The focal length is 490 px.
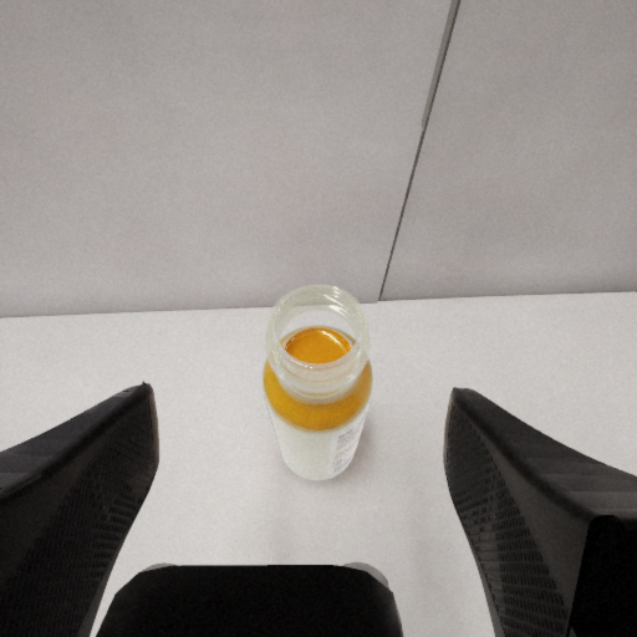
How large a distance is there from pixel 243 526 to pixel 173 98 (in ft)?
0.84

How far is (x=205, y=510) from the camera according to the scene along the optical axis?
32.4 centimetres

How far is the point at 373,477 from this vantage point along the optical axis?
1.096 ft

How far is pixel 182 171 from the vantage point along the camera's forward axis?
0.26m

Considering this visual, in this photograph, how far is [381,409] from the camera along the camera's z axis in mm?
356

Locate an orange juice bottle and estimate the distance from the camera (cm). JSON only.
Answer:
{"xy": [324, 417], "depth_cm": 21.2}

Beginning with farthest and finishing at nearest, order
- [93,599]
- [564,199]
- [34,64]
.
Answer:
1. [564,199]
2. [34,64]
3. [93,599]

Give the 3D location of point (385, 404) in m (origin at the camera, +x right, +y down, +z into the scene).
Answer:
(0.049, 0.063, 0.357)

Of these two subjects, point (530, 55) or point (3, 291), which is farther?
point (3, 291)

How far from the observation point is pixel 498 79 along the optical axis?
0.714 feet

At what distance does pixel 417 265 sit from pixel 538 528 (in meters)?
0.29

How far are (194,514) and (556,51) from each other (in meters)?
0.33

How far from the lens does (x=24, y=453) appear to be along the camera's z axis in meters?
0.08

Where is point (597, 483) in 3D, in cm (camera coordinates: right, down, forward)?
(4.0, 2.4, 7.0)

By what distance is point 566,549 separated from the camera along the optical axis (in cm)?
6.2

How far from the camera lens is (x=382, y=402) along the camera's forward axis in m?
0.36

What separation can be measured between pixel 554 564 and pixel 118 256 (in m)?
0.31

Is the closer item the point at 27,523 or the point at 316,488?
the point at 27,523
